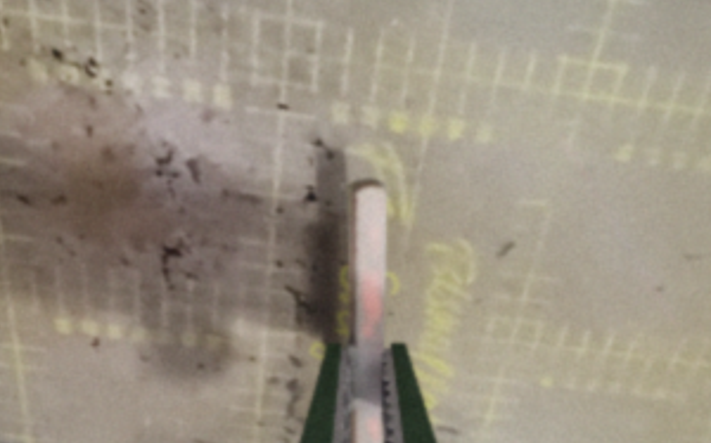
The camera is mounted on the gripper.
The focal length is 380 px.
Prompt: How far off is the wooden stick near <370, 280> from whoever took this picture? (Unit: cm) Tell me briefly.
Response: The depth at the wooden stick near <370, 280> is 11.6 centimetres.

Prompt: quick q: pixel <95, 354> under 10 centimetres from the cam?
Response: no

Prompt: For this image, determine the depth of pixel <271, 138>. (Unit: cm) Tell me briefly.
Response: The image puts pixel <271, 138> at a depth of 13.3 centimetres.

